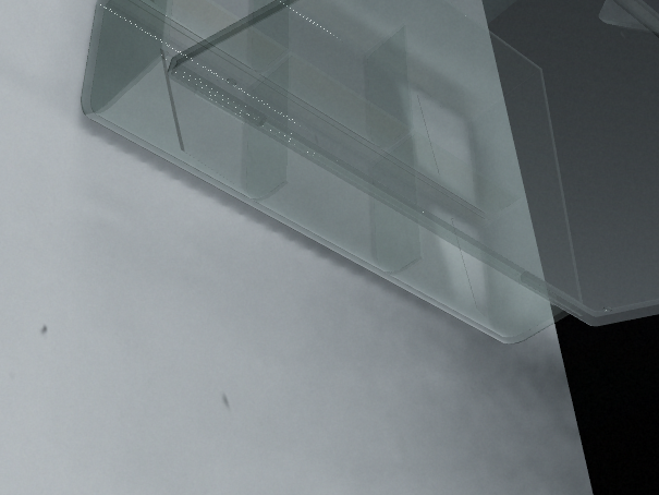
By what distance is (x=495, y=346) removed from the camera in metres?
0.476

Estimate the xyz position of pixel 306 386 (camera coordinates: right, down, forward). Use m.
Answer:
(-0.007, 0.042, 0.397)

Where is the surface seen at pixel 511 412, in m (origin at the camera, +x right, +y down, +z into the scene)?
(0.065, 0.059, 0.462)

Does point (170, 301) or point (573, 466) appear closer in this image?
point (170, 301)

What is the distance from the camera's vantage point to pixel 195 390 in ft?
1.195

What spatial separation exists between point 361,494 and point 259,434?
1.55 inches

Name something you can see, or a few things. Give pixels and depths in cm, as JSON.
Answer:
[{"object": "translucent divided box", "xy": [248, 61], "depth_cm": 33.0}]

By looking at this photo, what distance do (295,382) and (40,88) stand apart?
0.380ft

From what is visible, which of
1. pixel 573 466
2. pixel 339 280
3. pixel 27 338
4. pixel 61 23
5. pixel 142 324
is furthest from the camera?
pixel 573 466

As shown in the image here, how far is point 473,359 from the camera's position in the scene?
463 millimetres

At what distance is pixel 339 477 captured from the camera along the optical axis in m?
0.387

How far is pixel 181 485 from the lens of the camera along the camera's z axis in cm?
34.4

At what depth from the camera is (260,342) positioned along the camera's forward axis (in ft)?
1.286

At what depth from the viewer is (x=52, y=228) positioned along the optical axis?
0.357m

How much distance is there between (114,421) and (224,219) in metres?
0.091

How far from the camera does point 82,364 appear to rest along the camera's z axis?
341 mm

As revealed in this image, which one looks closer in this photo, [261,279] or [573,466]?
[261,279]

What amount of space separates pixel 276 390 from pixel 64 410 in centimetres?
7.6
